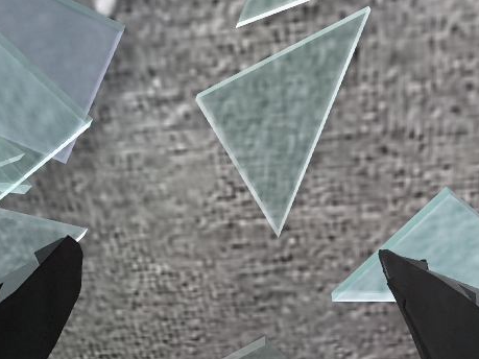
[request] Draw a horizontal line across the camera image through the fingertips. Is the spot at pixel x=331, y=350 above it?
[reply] no
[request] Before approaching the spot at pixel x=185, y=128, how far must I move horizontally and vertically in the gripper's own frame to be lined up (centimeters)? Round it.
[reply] 2cm left and 2cm up
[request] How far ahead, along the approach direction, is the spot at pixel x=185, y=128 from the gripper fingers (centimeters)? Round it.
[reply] 5cm
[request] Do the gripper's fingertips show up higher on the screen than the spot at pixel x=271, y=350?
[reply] yes
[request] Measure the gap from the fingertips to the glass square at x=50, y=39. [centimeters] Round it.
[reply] 8cm
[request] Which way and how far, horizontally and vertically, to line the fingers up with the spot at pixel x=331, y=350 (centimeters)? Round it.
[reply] 4cm right and 7cm down
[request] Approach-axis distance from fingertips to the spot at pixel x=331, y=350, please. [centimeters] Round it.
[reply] 5cm
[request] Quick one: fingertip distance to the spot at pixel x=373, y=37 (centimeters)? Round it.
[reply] 7cm
